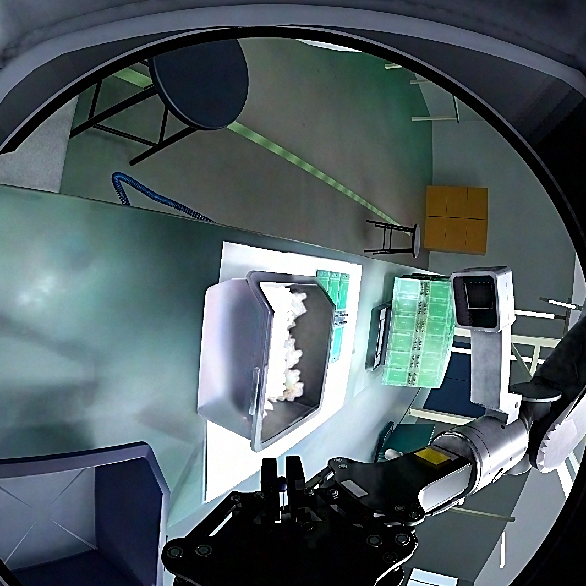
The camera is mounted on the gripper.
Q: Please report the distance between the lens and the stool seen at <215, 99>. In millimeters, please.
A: 647 millimeters.
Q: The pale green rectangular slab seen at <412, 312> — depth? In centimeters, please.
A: 81.3 centimeters.
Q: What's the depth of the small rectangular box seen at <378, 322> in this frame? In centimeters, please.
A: 76.8 centimeters.
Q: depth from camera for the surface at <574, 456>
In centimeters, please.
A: 61.2 centimeters.
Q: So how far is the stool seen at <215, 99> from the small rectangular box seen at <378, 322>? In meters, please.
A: 0.616 meters.
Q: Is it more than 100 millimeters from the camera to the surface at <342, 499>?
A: Yes.
